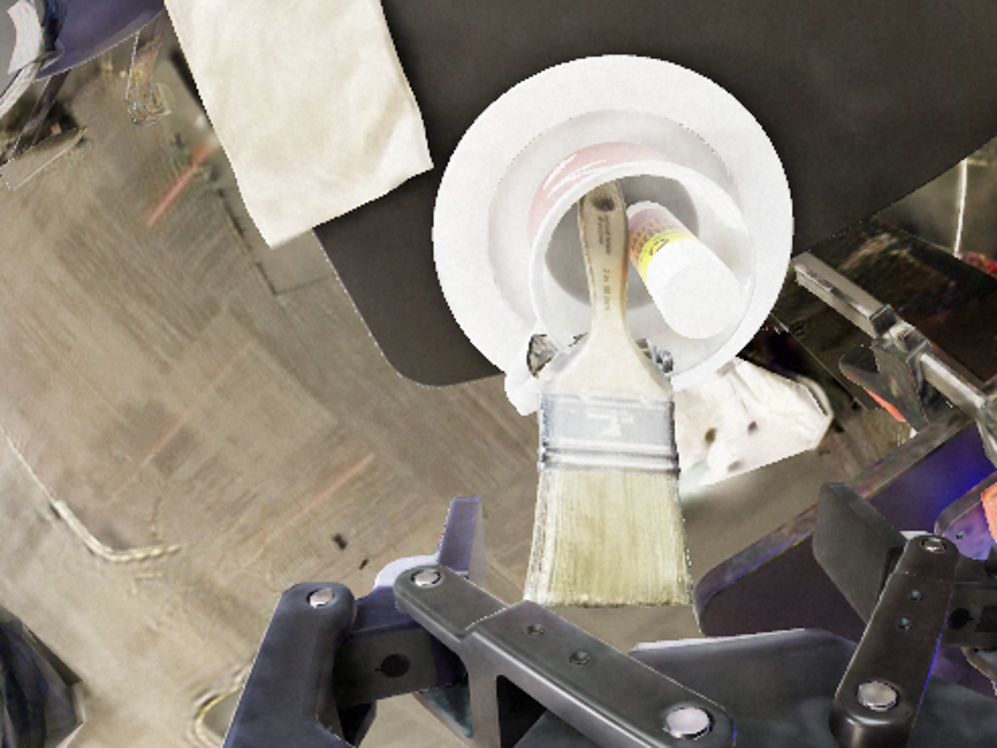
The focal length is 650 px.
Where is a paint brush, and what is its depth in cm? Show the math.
Pixel: (586, 434)
Opposite edges: (539, 393), (674, 393)
Apparent span = 674 − 539 = 135 px
True span ≈ 5.7 cm
Depth = focal length × true span ÷ apparent span = 650 × 5.7 ÷ 135 = 27.4 cm
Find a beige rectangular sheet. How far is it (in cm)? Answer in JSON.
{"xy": [337, 71], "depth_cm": 28.3}
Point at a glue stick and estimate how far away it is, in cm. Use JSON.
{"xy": [653, 226], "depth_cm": 27.8}
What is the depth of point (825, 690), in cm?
8.2
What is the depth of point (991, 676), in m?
0.110
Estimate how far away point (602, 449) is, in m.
0.250
